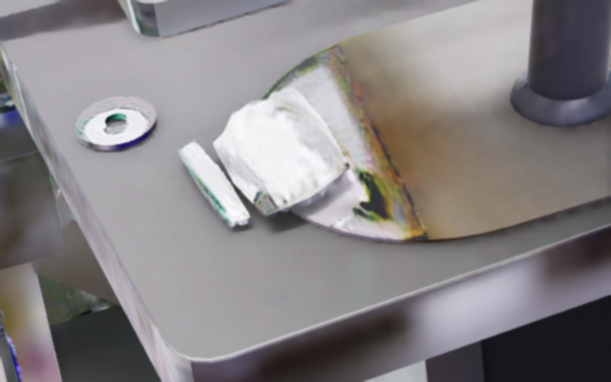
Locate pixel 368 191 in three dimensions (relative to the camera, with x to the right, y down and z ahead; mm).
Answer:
(18, 0, 630)

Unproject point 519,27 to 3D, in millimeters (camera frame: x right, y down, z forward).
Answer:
(67, -51, 690)

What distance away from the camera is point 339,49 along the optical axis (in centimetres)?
69.3

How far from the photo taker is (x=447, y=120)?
2.144 ft

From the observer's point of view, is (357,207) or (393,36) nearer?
(357,207)

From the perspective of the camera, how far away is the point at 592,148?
0.635 meters

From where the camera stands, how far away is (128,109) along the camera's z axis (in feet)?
2.227

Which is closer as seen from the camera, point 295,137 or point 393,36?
point 295,137

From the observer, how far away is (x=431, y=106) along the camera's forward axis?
0.660 meters

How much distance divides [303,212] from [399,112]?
52mm

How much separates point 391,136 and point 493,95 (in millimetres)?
35

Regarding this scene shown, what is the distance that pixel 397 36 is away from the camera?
695mm

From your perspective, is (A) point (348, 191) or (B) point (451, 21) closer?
(A) point (348, 191)

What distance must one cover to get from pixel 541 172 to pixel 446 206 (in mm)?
30

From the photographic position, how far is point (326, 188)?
2.058 feet

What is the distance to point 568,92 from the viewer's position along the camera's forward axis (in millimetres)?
640

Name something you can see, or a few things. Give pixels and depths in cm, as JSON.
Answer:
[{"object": "washer", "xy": [97, 137], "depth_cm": 66.9}, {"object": "small bag", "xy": [289, 167], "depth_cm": 63.2}]

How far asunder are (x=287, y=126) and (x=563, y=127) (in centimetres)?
8.1
